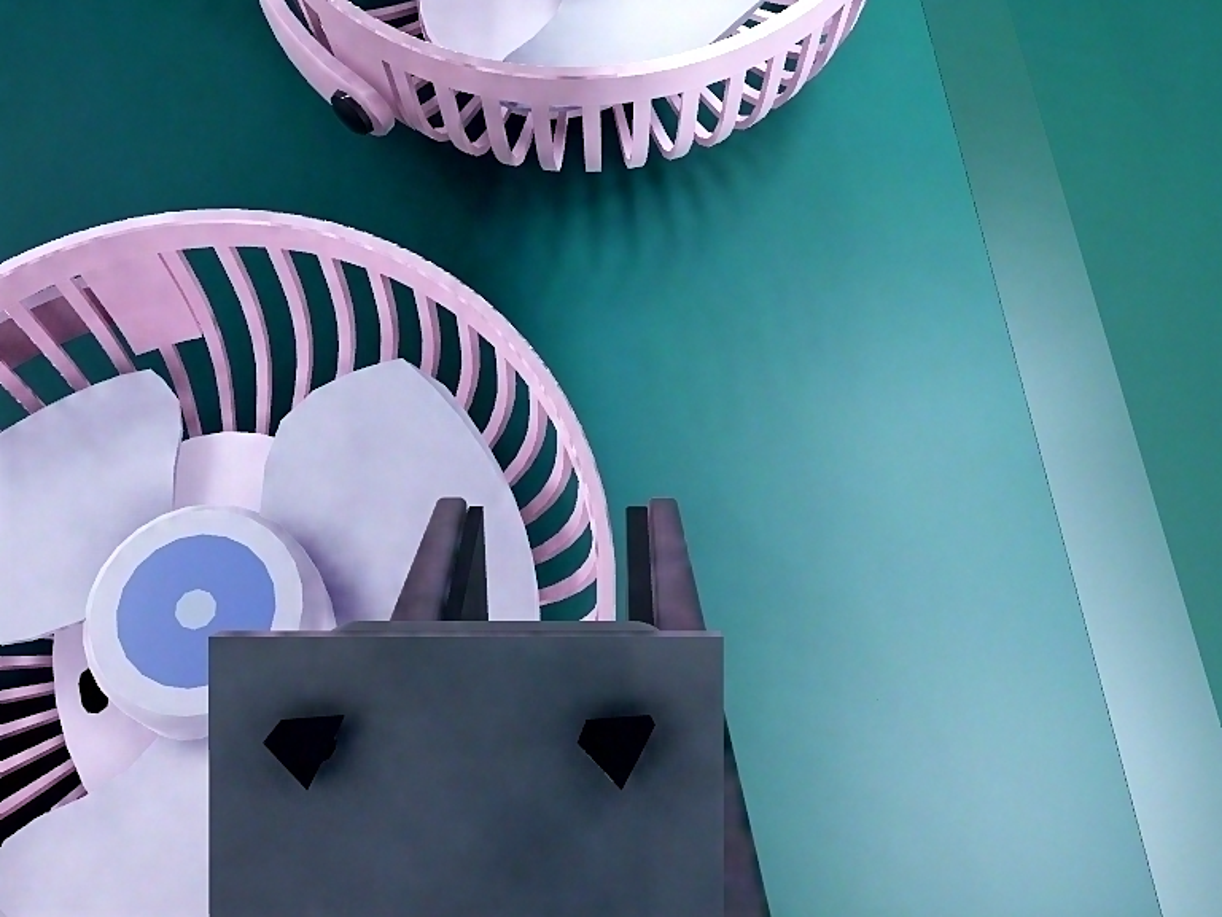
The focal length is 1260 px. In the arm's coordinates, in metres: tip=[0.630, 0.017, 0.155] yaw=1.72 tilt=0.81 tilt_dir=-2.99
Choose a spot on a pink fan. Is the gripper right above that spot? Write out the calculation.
Pink fan: pixel (132, 691)
Where the gripper would land: (580, 724)
Error right in the picture ≈ -0.080 m
Error up in the picture ≈ -0.004 m
Picture right, in the arm's axes = (cos(yaw), sin(yaw)) = (cos(1.72), sin(1.72)) = (-0.149, 0.989)
Picture up, in the arm's axes = (-sin(yaw), cos(yaw)) = (-0.989, -0.149)
Move = error right × picture right + error up × picture up = -0.080 × (-0.149, 0.989) + (-0.004) × (-0.989, -0.149) = (0.016, -0.079) m
Goal = tip + move = (0.630, 0.017) + (0.016, -0.079) = (0.646, -0.062) m
Length of the move = √(0.016² + (-0.079)²) = 0.081 m
Lined up (within 0.02 m)? 0.081 ≥ 0.02, so no
